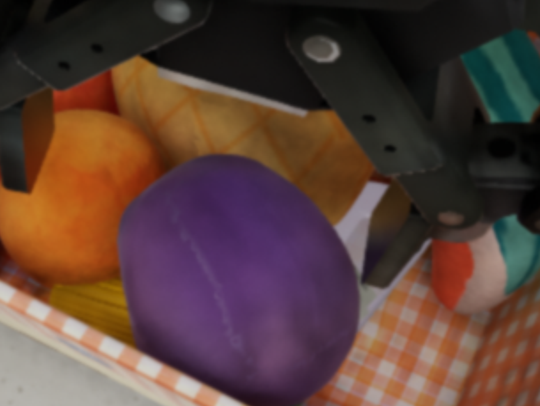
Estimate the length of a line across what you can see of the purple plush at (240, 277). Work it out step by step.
True size ≈ 7.4 cm
Edge pixels: (121, 216), (355, 336)
Size in pixels = √((355 - 121)² + (336 - 216)²) = 263 px
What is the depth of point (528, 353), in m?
0.280
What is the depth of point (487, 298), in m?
0.309
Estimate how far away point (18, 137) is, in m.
0.201
